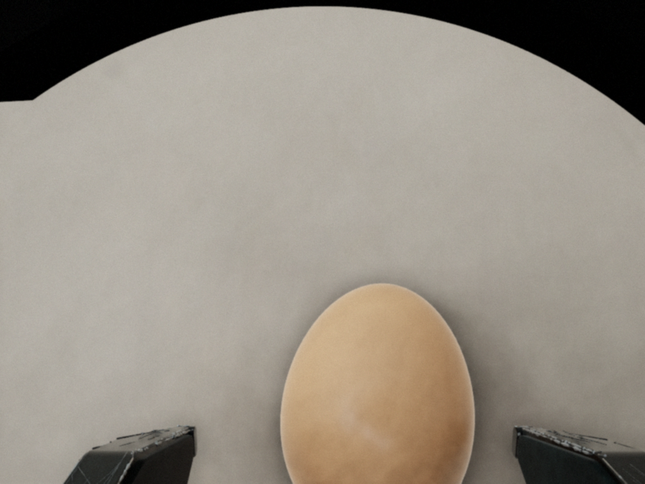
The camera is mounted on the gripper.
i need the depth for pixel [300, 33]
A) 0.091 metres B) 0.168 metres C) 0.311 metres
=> B
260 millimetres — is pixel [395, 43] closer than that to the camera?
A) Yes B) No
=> A
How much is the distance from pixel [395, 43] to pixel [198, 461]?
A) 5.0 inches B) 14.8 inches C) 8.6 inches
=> A
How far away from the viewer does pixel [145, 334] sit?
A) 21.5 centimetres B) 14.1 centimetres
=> B
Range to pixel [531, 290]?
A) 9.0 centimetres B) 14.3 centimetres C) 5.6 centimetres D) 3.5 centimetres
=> B
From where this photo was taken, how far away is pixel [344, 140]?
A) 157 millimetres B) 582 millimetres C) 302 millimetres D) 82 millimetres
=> A
